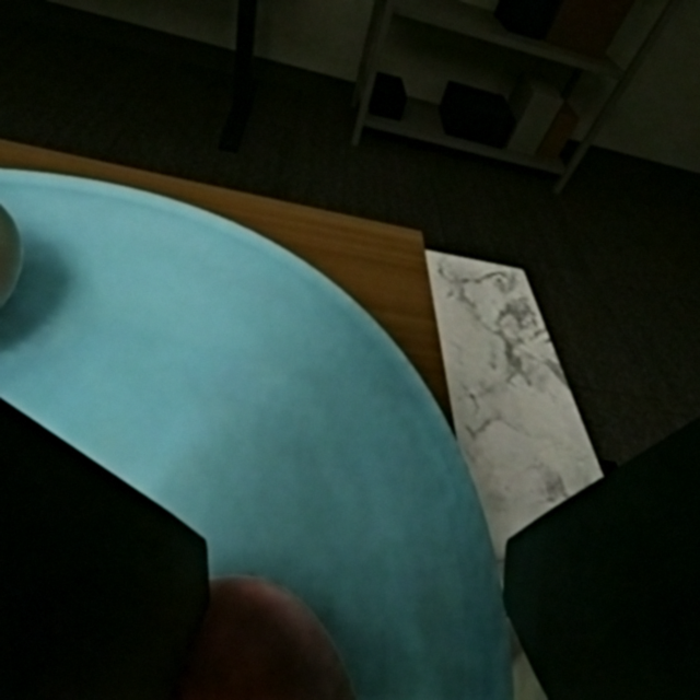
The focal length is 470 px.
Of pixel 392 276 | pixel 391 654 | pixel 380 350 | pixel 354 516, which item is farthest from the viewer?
pixel 392 276

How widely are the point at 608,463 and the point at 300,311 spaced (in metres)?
1.33

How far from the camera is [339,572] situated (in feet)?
0.40

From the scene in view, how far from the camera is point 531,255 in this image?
6.078 ft

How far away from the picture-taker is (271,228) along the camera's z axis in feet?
0.70

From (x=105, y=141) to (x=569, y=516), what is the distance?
1973mm

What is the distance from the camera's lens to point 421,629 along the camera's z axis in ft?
0.37

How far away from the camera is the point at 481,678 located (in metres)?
0.10

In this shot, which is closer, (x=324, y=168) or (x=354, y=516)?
(x=354, y=516)

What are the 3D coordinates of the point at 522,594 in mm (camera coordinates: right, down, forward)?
(25, 36, 70)

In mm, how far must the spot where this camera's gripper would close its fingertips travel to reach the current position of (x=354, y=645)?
46

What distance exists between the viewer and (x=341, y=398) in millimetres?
152

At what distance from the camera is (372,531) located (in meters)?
0.13

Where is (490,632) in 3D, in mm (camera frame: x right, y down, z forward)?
(31, 62, 105)

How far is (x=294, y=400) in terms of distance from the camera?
15.1 cm

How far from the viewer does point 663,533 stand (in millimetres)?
40

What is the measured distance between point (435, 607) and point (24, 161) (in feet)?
0.76

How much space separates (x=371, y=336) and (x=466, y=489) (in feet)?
0.19

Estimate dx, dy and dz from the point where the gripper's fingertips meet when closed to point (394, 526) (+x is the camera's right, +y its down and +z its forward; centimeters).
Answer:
(1.1, 1.2, 5.0)

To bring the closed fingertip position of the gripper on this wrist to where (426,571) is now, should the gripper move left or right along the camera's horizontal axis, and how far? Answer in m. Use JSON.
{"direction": "right", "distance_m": 0.018}

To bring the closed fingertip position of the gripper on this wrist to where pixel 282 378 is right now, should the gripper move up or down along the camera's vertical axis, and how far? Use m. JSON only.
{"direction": "up", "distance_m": 0.026}

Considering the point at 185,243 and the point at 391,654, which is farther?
the point at 185,243

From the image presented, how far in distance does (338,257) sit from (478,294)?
0.24 m

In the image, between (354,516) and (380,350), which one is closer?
(354,516)

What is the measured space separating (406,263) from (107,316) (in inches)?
5.06

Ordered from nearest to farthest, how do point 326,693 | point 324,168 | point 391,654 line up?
point 326,693 < point 391,654 < point 324,168

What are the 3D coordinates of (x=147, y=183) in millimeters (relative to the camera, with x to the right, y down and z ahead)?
(-91, -75, 214)
